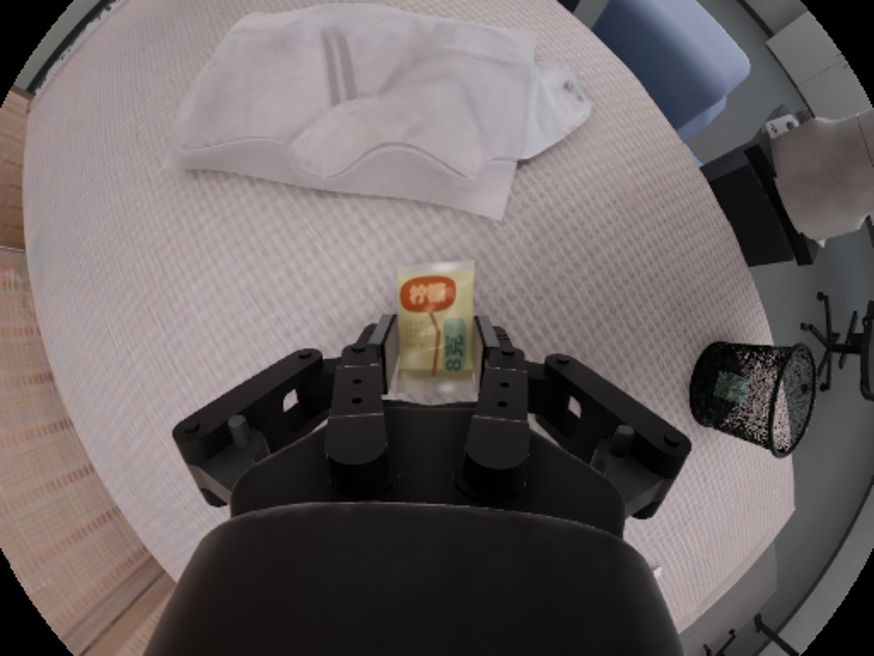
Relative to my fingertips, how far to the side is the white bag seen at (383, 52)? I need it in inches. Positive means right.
-1.4
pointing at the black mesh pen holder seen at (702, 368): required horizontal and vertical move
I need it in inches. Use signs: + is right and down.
(9.2, 2.2)
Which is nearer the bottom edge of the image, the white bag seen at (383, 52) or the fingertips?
the fingertips
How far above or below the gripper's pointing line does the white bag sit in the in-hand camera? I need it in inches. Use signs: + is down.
-6.6
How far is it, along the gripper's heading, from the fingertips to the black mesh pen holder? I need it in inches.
2.5
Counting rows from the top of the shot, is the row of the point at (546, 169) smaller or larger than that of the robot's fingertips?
smaller
